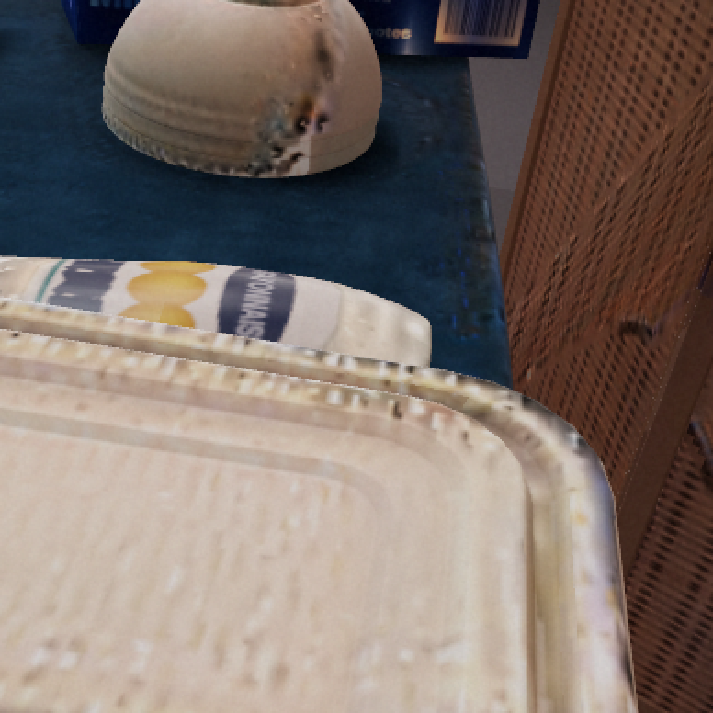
Which is the closer of the two, pixel column 475, row 464 or pixel column 135, row 679?
pixel column 135, row 679

Which one is farther, camera-wise: pixel column 2, row 342 or pixel column 361, row 638?
pixel column 2, row 342

What's the length of the vector from pixel column 361, row 638 to pixel column 2, row 342? I need it in metres.
0.086

I need the actual distance from pixel column 103, row 576 to pixel column 418, row 563, not the on-screen one. I need it in metres.
0.044

